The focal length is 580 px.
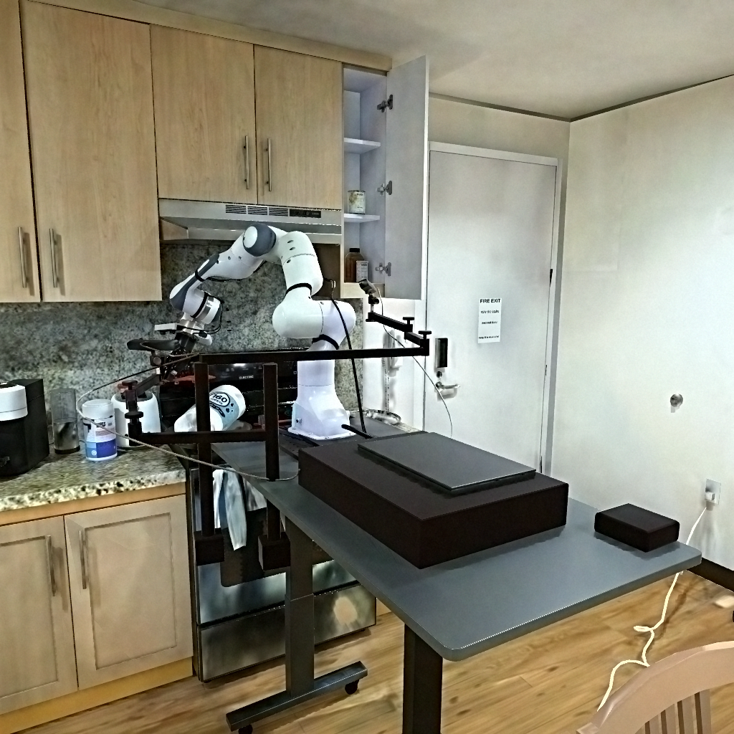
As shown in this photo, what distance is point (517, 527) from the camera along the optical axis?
1.094 m

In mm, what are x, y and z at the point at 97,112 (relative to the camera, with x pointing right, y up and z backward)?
(-938, 888, -2008)

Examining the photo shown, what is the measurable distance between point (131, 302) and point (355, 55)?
1.406m

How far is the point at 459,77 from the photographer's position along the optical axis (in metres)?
2.763

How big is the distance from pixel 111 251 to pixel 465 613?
181.9cm

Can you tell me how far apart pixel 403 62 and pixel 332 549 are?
2287 mm

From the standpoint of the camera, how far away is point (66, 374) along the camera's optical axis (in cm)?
233.8

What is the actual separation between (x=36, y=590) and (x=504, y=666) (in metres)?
1.729

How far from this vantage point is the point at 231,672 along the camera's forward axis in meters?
2.238

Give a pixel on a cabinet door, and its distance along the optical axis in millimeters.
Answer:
(288, 130), 2345 millimeters

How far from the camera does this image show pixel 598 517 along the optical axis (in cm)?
113.2

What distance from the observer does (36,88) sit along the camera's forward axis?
6.277 feet

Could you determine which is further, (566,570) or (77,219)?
(77,219)

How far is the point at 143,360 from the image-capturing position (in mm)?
2474

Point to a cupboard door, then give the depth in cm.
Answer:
[122, 549], 198.9 cm

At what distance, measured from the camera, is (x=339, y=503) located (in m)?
1.203

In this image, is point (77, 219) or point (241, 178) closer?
point (77, 219)

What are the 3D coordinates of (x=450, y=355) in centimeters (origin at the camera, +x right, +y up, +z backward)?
(47.5, 6.3, -327.5)

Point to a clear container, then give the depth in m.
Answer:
(71, 432), 2.194 m

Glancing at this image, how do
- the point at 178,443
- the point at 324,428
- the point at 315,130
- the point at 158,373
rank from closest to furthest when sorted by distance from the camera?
the point at 178,443 < the point at 324,428 < the point at 158,373 < the point at 315,130

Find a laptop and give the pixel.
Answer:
[419,457]
